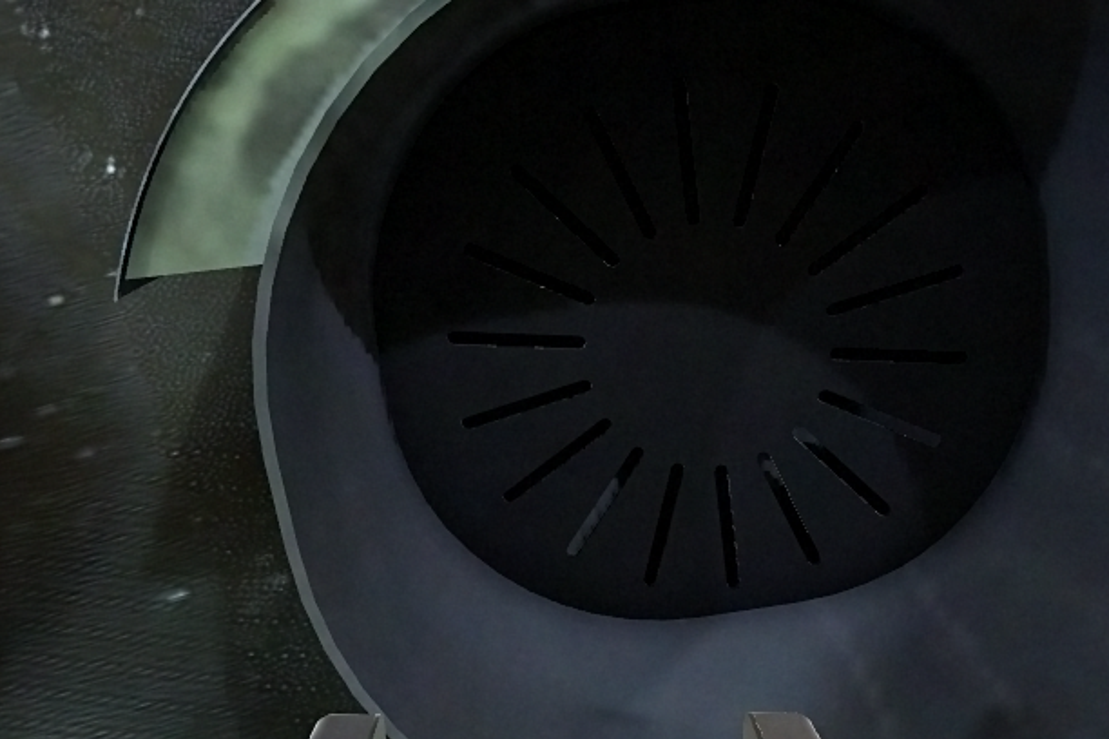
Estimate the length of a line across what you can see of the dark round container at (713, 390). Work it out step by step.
Real size ≈ 18.9 cm
Opposite edges: (379, 351), (1038, 265)
Apparent size = √((1038 - 379)² + (351 - 265)²) = 665 px
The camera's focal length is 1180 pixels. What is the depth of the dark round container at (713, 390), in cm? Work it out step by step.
Depth = focal length × real size / apparent size = 1180 × 18.9 / 665 = 33.5 cm
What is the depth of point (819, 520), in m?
0.35
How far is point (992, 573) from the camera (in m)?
0.32
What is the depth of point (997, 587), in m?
0.31
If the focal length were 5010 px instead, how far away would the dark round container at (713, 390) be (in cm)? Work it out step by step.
Depth = focal length × real size / apparent size = 5010 × 18.9 / 665 = 142.4 cm
